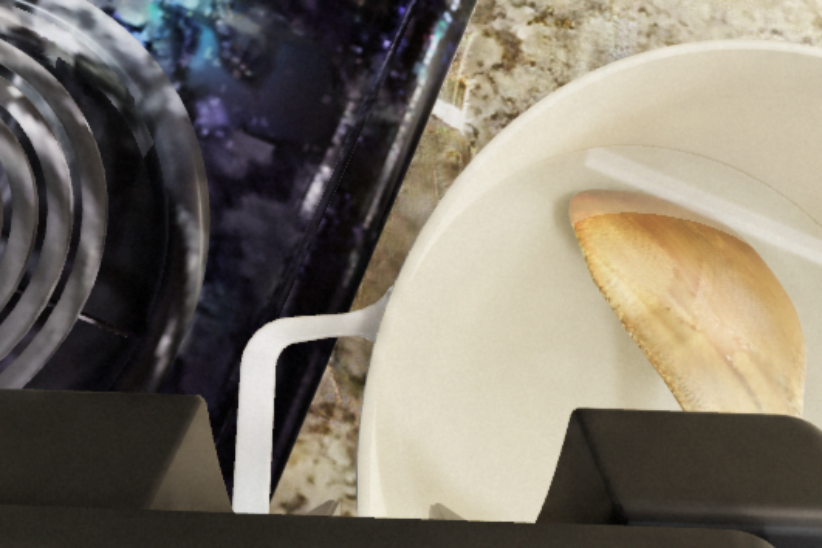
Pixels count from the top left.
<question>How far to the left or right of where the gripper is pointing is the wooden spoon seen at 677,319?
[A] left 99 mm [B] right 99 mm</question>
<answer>B</answer>
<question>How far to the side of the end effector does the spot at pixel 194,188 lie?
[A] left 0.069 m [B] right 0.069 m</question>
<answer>A</answer>
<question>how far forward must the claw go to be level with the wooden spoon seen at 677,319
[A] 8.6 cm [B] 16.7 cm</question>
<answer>A</answer>
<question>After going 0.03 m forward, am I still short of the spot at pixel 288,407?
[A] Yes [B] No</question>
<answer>A</answer>
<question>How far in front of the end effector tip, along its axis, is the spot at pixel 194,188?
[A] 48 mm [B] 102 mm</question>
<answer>B</answer>
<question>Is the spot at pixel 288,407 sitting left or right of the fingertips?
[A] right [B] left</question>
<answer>B</answer>
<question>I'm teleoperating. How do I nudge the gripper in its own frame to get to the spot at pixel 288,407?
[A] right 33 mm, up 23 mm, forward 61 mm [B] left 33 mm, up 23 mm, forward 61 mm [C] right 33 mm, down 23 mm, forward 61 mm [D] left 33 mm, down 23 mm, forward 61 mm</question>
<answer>D</answer>
